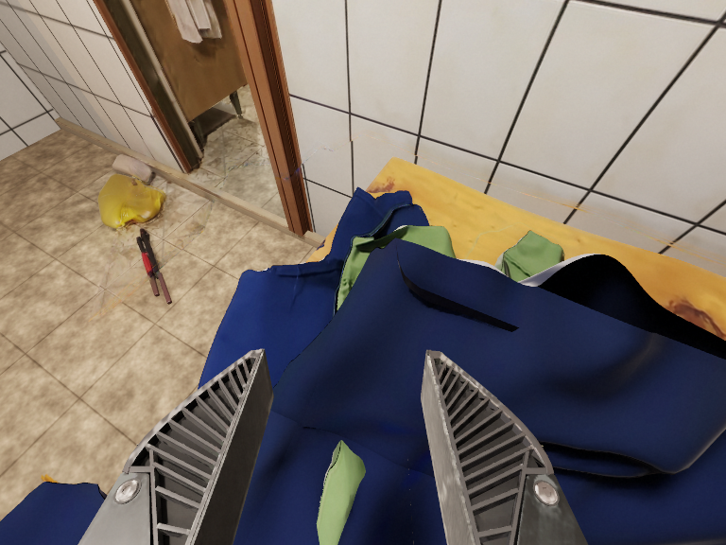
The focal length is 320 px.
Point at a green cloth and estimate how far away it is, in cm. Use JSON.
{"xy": [332, 513], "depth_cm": 22.6}
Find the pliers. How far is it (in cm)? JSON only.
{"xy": [148, 264], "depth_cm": 145.2}
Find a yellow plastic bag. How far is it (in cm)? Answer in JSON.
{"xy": [126, 197], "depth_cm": 162.7}
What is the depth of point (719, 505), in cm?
21.2
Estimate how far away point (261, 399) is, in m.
0.11
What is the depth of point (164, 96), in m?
1.50
